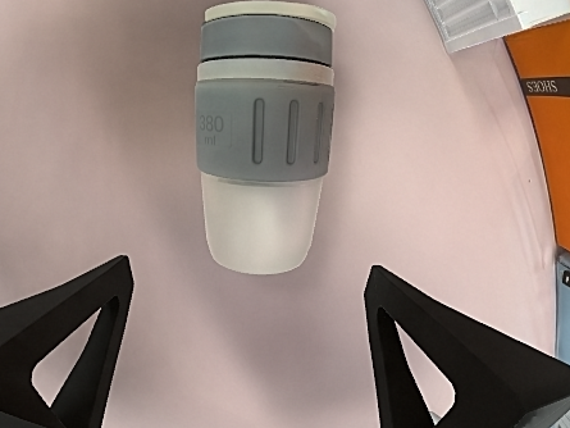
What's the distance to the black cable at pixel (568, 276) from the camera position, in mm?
251
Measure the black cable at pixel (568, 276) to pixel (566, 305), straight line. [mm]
53
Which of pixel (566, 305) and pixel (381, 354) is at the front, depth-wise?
pixel (381, 354)
